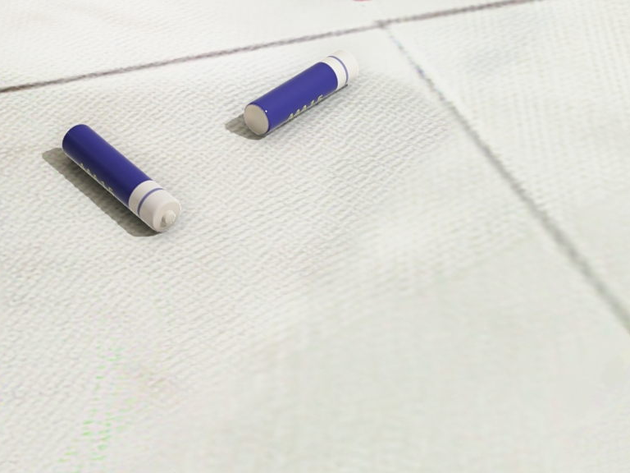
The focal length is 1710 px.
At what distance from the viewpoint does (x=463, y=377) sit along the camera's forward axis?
438mm

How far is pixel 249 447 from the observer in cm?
41.2

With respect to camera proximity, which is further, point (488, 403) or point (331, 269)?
point (331, 269)

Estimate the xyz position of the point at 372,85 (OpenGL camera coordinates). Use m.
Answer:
(0.018, 0.047, -0.534)

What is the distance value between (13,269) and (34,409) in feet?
0.170

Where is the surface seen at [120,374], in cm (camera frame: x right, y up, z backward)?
(-4.9, -3.4, -42.7)

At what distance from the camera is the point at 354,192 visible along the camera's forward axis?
492mm

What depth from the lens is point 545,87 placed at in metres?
0.543

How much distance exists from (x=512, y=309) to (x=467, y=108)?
92 mm

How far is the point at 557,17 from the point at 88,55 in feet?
0.522

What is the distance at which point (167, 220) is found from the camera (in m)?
0.466

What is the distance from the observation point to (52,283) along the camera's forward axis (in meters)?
0.450

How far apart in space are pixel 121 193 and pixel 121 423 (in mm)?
81

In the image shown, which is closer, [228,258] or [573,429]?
[573,429]

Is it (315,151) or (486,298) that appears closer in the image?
(486,298)

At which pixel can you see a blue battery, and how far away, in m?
(130, 181), 0.470 m

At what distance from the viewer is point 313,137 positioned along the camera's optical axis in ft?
1.676

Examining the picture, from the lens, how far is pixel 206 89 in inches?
20.64
